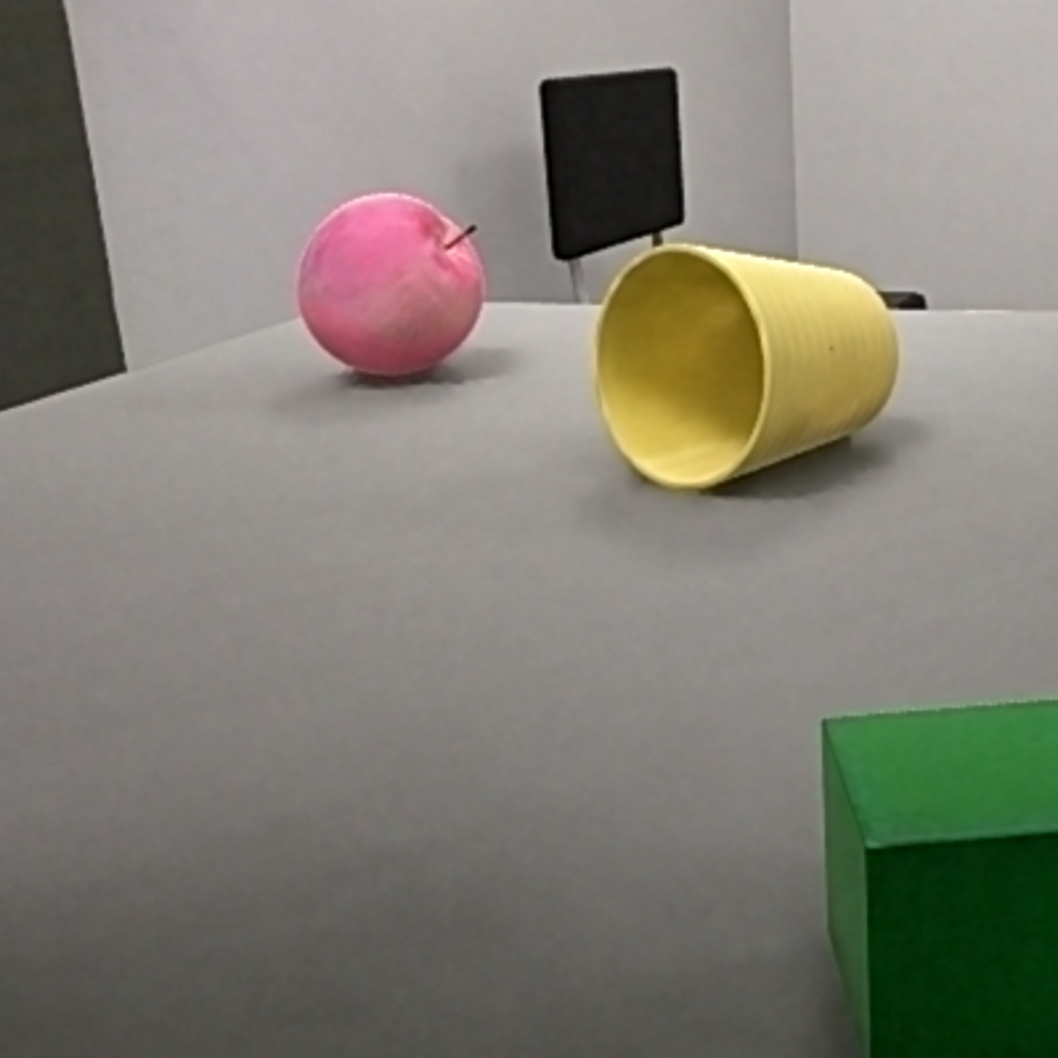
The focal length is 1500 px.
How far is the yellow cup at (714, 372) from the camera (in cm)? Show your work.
Real span ≈ 10.0 cm
Edges: (594, 352), (888, 401)
Apparent span = √((888 − 594)² + (401 − 352)²) = 298 px
Depth = focal length × real span / apparent span = 1500 × 10.0 / 298 = 50.3 cm
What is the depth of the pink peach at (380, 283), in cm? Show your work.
Real span ≈ 7.9 cm
Edges: (297, 283), (484, 283)
Apparent span = 484 − 297 = 187 px
Depth = focal length × real span / apparent span = 1500 × 7.9 / 187 = 63.4 cm
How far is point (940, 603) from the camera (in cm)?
37.4
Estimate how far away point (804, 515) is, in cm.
44.7
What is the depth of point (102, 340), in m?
1.565
